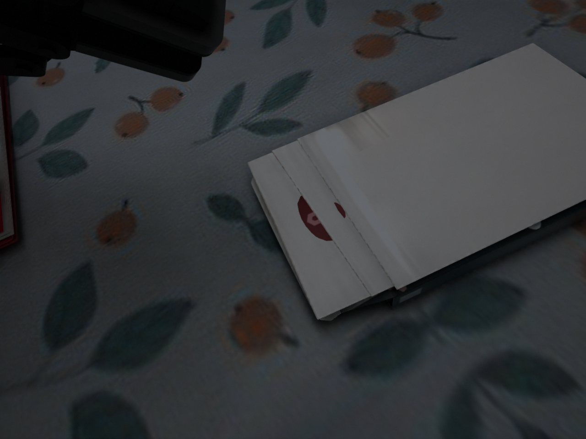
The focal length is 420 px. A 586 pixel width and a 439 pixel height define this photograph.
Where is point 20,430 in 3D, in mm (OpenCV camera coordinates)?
(-114, 88, 175)

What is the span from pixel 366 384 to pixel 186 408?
73 millimetres

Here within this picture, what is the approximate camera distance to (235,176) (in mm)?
234

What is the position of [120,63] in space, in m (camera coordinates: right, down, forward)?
(-0.056, -0.050, 0.135)

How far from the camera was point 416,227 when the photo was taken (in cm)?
17.7

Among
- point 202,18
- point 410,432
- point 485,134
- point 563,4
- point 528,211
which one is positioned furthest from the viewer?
point 563,4

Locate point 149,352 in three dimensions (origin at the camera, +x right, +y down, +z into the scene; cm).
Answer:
(-6.4, 5.9, 18.5)

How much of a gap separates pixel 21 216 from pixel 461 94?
252 millimetres

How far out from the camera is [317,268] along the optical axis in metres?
0.176

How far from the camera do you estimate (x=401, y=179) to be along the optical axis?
0.627 feet

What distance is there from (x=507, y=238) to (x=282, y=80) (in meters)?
0.170

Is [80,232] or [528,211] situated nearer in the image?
[528,211]

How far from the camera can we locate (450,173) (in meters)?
0.189

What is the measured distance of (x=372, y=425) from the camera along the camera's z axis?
156mm

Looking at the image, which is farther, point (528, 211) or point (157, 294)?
point (157, 294)

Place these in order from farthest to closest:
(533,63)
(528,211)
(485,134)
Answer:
(533,63) > (485,134) > (528,211)

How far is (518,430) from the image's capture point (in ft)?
0.486

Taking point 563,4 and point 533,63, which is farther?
point 563,4

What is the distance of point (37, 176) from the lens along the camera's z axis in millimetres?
256

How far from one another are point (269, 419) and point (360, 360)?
4.3 centimetres

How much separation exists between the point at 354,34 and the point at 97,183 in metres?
0.195

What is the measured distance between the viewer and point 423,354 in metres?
0.167

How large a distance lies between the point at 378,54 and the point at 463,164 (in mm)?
120
